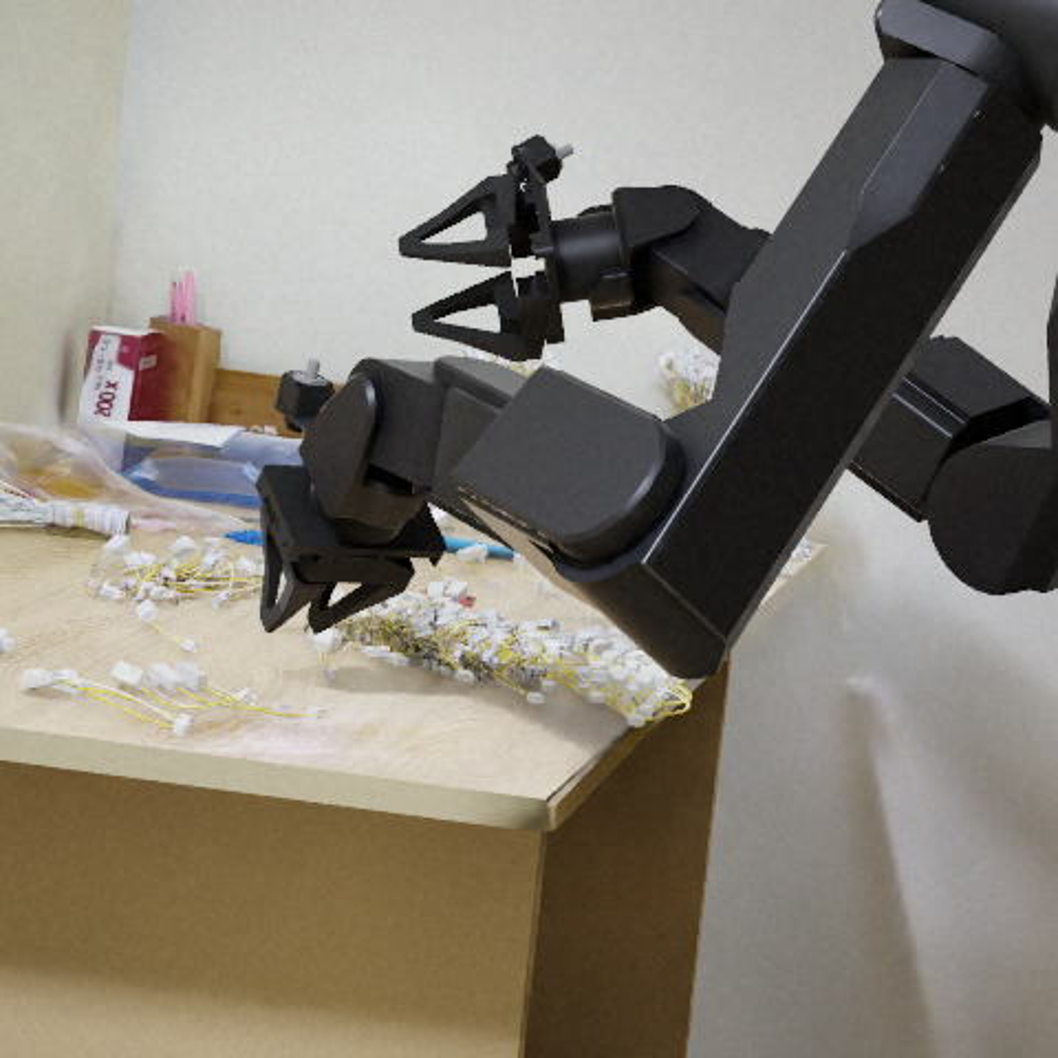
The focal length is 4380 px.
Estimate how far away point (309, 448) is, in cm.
250.1
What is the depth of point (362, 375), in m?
2.46
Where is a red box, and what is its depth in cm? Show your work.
Position in the image: (124, 347)
Edges: (83, 368), (140, 376)
Apparent span = sqrt((140 - 83)^2 + (376 - 368)^2) = 58 px
Actual span ≈ 4.7 cm
Depth = focal length * actual span / apparent span = 4380 * 4.7 / 58 = 354.9 cm
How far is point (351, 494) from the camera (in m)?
2.47
